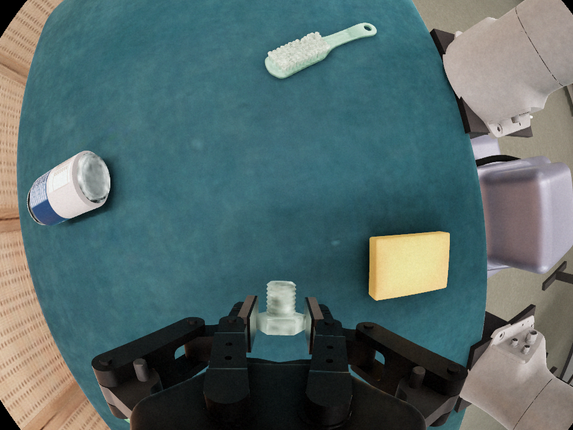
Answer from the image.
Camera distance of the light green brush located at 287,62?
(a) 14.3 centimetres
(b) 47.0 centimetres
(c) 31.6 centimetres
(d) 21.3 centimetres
d
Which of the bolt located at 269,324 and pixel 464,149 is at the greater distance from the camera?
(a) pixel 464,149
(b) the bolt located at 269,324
a
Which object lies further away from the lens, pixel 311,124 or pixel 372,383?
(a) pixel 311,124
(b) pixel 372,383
a
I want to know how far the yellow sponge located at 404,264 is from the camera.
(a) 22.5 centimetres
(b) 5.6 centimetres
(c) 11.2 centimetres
a
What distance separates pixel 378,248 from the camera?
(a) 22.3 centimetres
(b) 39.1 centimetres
a
